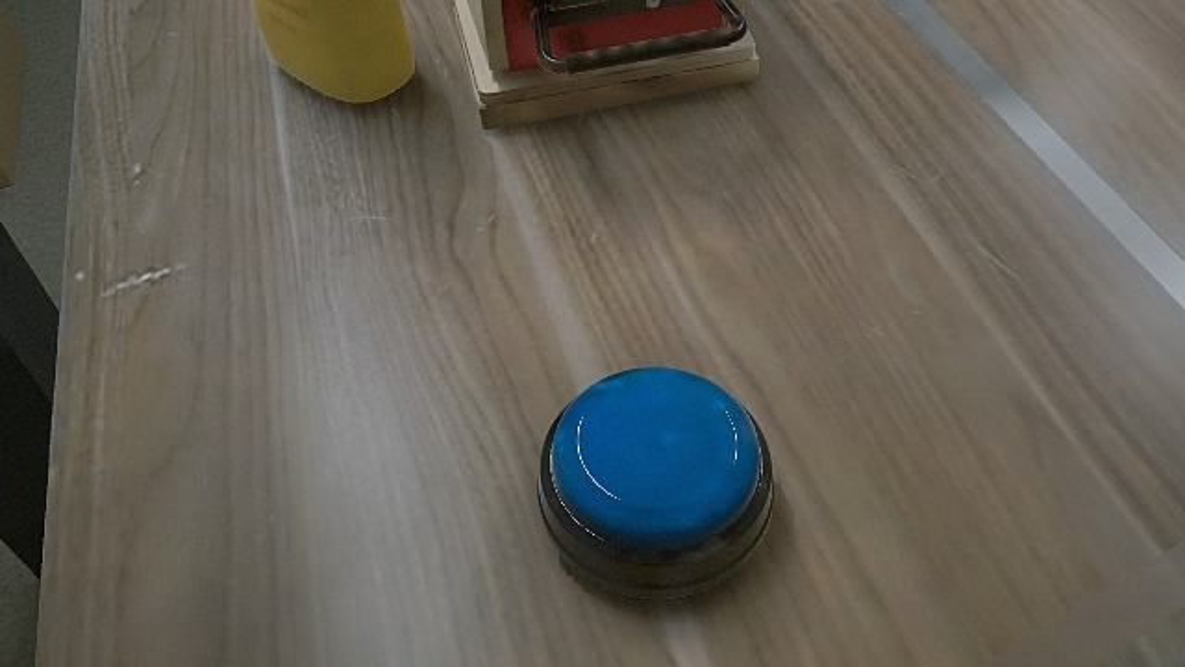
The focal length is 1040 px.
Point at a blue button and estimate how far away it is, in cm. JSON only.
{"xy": [698, 460], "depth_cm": 35.7}
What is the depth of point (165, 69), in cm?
60.1
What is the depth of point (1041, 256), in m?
0.47
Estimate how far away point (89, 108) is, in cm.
58.0
